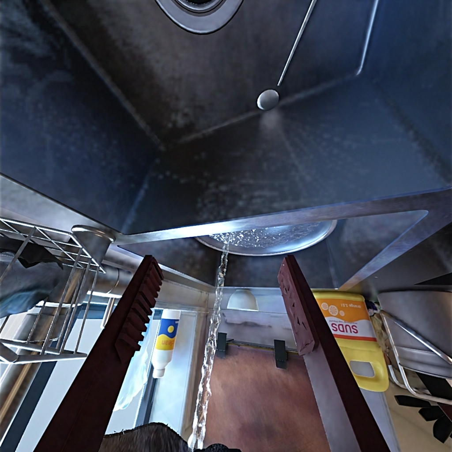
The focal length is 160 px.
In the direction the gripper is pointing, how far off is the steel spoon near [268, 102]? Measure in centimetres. ~22.3 centimetres.
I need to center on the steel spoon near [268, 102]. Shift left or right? Right.
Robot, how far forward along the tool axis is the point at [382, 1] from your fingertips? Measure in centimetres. ~18.9 centimetres.
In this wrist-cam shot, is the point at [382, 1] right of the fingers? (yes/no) Yes.
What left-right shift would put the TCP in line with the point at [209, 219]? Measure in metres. Left: 0.014 metres.
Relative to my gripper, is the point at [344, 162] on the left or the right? Right.
